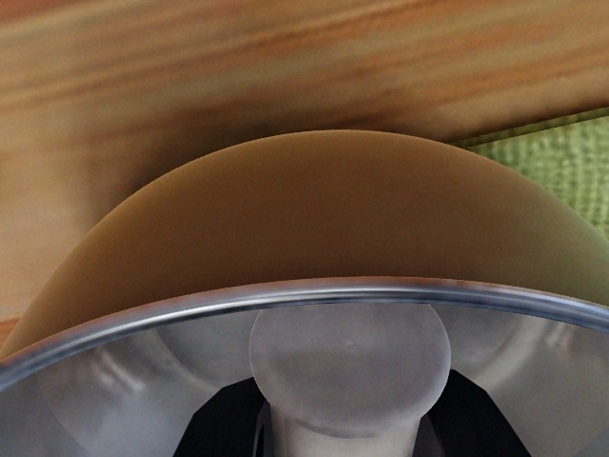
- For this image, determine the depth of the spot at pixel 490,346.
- Estimated at 13.6 cm.
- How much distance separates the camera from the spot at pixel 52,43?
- The camera is 9.6 cm from the spot at pixel 52,43.
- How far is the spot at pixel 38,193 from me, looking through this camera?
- The depth is 11.5 cm.
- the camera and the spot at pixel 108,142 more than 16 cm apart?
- no
